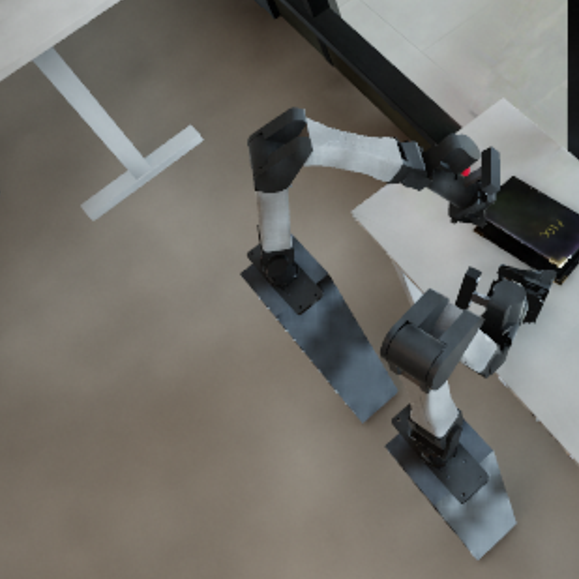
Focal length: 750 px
[INFO] camera range to the black folder located at [544, 238]: 1.4 m
[INFO] point [171, 454] camera range: 2.4 m
[INFO] point [223, 193] z distance from camera: 2.8 m
[INFO] nearer item, point [544, 341] vs point [493, 564]: Point [544, 341]
[INFO] dist the black folder located at [544, 238] to point [315, 21]: 1.6 m
[INFO] point [223, 193] to point [10, 29] dist: 0.8 m
[INFO] point [10, 29] depth: 2.3 m
